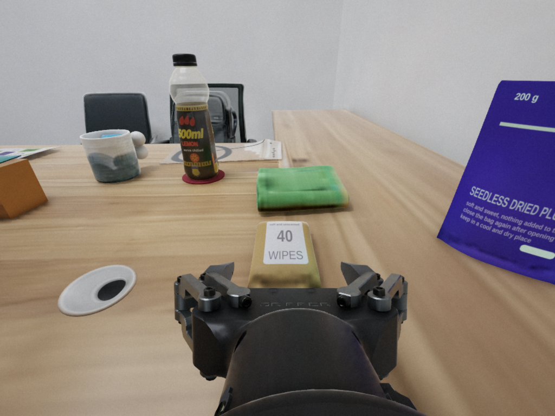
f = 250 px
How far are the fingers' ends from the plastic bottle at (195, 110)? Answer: around 369 mm
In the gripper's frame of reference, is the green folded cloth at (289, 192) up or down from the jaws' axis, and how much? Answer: 64 mm up
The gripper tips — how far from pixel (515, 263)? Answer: around 272 mm
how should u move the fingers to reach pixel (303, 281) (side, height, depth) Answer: 17 mm to the right, 23 mm down, 16 mm forward
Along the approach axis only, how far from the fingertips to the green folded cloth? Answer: around 188 mm
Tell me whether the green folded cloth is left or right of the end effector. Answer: right
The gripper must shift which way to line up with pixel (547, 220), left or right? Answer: right
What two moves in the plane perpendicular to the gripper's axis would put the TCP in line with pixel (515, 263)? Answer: 265 mm to the right, 17 mm down
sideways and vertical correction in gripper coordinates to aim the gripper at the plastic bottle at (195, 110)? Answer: 163 mm to the left, 216 mm up
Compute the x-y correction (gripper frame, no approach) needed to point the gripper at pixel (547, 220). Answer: 276 mm to the right, 35 mm up
